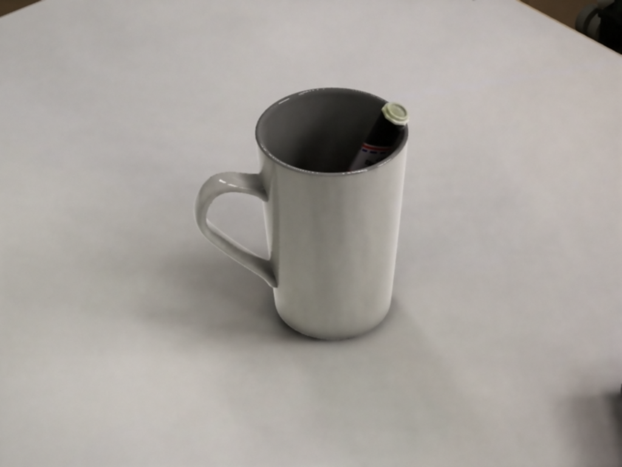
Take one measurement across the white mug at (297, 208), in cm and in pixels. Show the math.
Physical span: about 13.9 cm
Edges: (285, 322), (310, 89)
Span in the image = sqrt((310 - 285)^2 + (322 - 89)^2) = 234 px
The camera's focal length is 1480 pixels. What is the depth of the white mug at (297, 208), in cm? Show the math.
Distance = focal length * physical span / span in the image = 1480 * 13.9 / 234 = 87.9 cm
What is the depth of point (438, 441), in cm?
81.0
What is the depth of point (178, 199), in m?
0.978
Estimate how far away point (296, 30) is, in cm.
113.9
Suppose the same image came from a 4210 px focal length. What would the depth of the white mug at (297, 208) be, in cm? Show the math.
Distance = focal length * physical span / span in the image = 4210 * 13.9 / 234 = 250.1 cm
